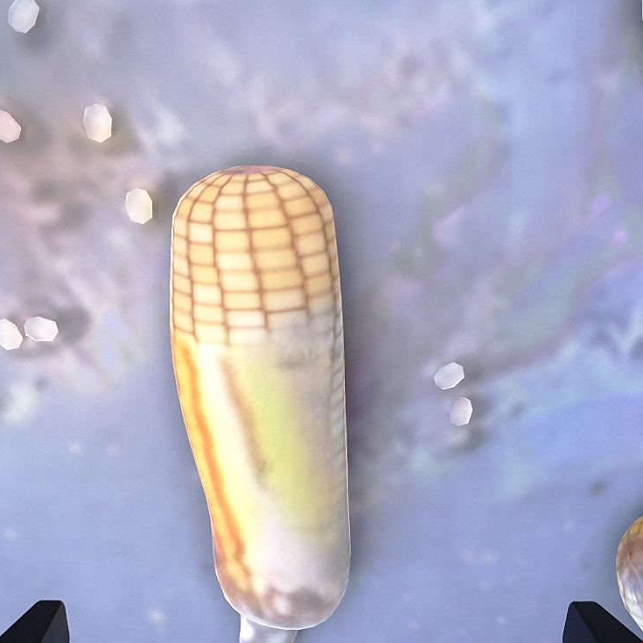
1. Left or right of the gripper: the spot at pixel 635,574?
right
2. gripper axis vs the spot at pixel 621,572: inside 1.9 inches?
no
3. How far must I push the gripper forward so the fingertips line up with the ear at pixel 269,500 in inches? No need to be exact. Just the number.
2
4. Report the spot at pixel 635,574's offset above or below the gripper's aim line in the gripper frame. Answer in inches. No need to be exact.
down: 2
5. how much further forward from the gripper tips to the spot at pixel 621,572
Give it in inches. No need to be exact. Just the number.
3
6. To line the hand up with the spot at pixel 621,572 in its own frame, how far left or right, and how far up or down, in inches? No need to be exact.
right: 4 and down: 2
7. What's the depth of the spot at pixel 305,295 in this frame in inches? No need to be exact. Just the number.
7
